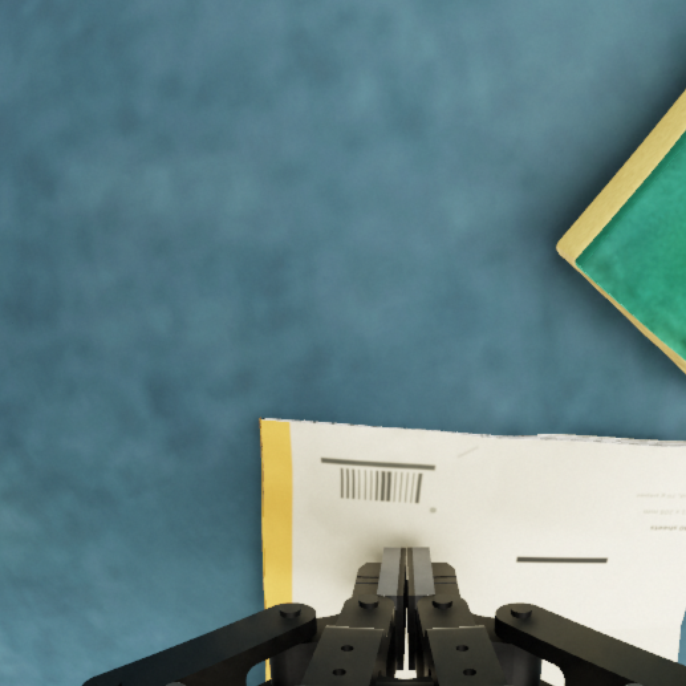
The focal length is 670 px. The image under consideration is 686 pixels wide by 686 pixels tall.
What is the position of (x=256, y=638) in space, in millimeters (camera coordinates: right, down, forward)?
(-19, 62, 131)

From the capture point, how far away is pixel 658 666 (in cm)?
10.9

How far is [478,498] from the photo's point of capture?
0.613ft

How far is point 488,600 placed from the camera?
0.196 m

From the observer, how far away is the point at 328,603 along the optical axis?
200 millimetres

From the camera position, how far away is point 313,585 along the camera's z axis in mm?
199

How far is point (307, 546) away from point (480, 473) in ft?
0.188

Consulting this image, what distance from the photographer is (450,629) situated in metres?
0.124

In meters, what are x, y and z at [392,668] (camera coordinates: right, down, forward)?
(0.011, 0.077, 0.145)

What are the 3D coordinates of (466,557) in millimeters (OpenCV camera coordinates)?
(37, 66, 193)

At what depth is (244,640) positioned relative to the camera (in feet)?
0.429

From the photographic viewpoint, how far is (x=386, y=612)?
14.3 cm

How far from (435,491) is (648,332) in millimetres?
75

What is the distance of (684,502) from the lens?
181mm
